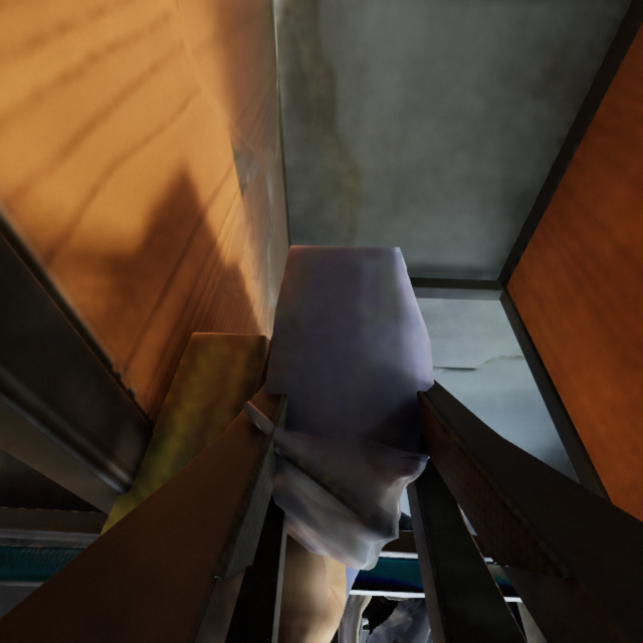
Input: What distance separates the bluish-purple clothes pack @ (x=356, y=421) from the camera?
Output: 72 mm or so.
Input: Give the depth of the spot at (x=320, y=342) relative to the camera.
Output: I'd say 82 mm.
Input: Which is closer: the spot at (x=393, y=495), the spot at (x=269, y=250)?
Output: It's the spot at (x=393, y=495).
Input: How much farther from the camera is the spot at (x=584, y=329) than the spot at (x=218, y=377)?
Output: Just about 191 mm.
